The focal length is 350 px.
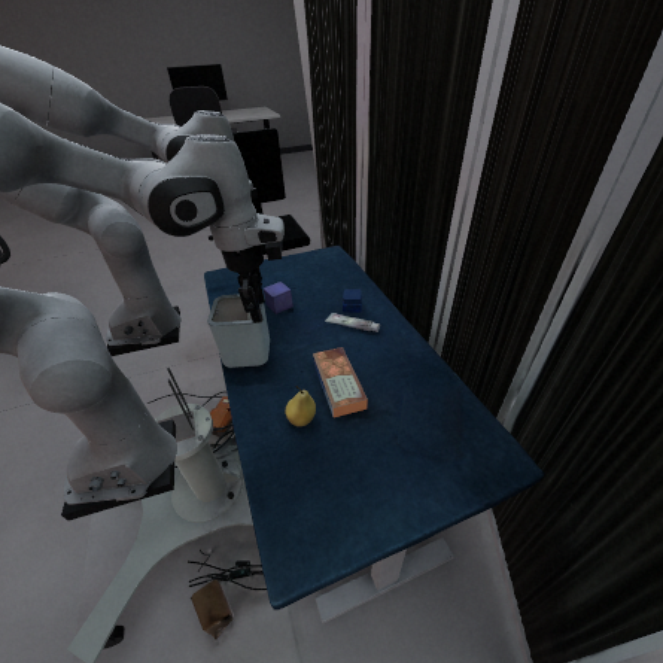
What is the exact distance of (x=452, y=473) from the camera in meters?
0.740

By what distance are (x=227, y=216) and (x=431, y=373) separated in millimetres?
659

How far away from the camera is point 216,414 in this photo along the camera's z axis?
66.34 inches

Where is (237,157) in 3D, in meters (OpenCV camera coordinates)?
(-0.148, -0.276, 0.562)

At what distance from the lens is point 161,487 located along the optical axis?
72.1 centimetres

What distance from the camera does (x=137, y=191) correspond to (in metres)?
0.545

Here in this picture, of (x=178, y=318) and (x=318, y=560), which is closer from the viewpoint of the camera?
(x=318, y=560)

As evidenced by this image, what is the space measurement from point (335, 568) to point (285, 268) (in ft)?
3.541

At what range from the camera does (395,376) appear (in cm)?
95.9

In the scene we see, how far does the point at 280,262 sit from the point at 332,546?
1.097 metres

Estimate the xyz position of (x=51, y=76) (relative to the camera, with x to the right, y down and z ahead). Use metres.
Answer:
(-0.522, -0.475, 0.667)

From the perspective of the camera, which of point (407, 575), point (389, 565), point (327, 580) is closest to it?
point (327, 580)

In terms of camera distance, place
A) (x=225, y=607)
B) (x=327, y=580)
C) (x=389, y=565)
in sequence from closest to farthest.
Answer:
1. (x=327, y=580)
2. (x=389, y=565)
3. (x=225, y=607)

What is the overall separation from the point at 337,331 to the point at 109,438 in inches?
26.33

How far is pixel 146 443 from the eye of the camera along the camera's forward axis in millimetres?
698

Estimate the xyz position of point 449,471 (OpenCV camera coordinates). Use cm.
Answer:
(25.3, 30.0, 74.2)

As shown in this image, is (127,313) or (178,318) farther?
(178,318)

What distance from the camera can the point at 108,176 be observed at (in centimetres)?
55.6

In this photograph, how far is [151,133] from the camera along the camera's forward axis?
34.91 inches

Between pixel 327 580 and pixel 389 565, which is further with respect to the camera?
pixel 389 565

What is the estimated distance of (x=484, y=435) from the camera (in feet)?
2.643

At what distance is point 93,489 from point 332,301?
842mm

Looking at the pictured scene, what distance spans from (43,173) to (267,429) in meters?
0.624
